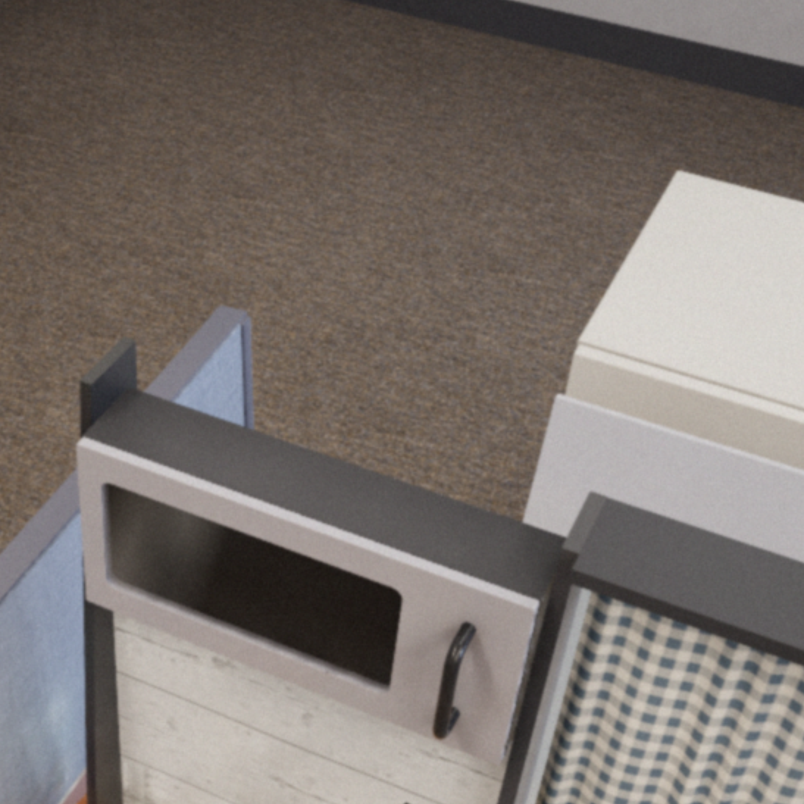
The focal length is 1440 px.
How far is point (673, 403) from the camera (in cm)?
153.3
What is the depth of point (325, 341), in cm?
277.6
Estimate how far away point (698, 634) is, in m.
0.88
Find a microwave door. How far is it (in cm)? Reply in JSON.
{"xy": [424, 659], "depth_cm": 91.9}
